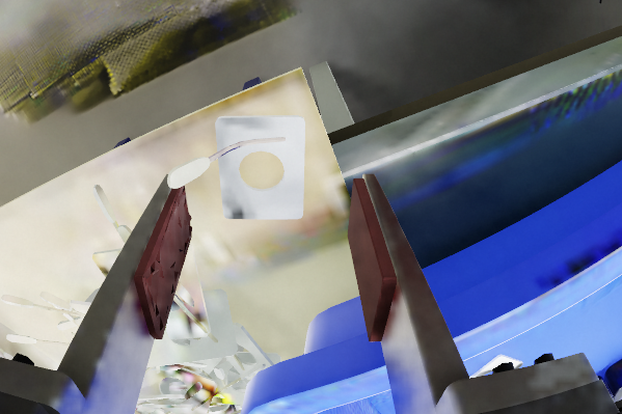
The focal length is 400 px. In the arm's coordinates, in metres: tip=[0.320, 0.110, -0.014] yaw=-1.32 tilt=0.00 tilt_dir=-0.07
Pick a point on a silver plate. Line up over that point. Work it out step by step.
Silver plate: at (267, 137)
Where the gripper would land: (271, 174)
Gap right in the image ≈ -0.001 m
Gap up in the image ≈ 0.015 m
Image right, in the arm's axes = (cos(yaw), sin(yaw)) = (cos(-1.32), sin(-1.32)) = (0.248, -0.969)
Image up, in the arm's axes = (-sin(yaw), cos(yaw)) = (0.969, 0.248)
Move = gap right · image right + gap up · image up = -0.001 · (0.248, -0.969) + 0.015 · (0.969, 0.248) = (0.014, 0.005) m
Goal = tip + move = (0.320, 0.110) + (0.014, 0.005) = (0.334, 0.115) m
Length of the move = √(0.014² + 0.005²) = 0.015 m
Already lined up (within 0.02 m)? 0.015 < 0.02, so yes
